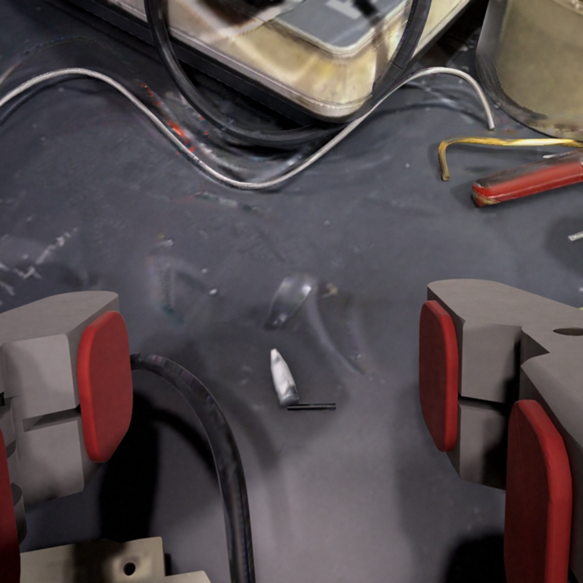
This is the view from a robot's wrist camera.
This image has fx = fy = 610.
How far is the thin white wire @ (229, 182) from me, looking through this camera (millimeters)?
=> 262
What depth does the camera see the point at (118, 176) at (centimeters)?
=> 26.9
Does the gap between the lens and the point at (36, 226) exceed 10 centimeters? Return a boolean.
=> True
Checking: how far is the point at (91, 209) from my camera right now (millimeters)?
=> 260
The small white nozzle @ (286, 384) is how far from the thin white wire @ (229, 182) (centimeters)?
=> 9.8
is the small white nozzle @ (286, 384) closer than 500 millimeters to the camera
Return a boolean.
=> True
